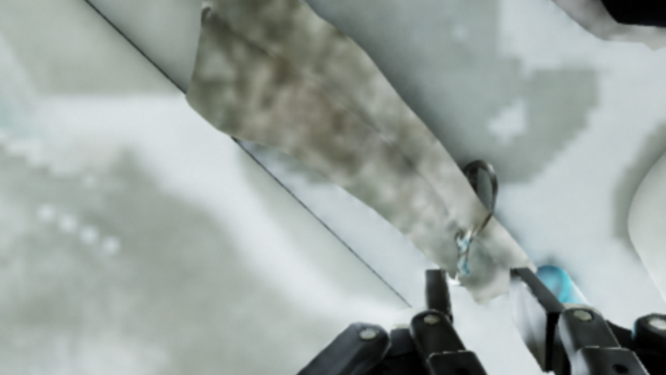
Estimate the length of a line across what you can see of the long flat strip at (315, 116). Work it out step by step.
True size ≈ 13.8 cm
Endpoints: (202, 6), (458, 254)
Apparent size = sqrt((458 - 202)^2 + (254 - 6)^2) = 356 px
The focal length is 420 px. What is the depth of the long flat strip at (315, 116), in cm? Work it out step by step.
Depth = focal length * true size / apparent size = 420 * 13.8 / 356 = 16.3 cm
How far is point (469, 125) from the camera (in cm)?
17.0
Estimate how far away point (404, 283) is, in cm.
24.1
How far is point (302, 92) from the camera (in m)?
0.137
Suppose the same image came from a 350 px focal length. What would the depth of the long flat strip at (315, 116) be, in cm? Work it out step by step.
Depth = focal length * true size / apparent size = 350 * 13.8 / 356 = 13.6 cm
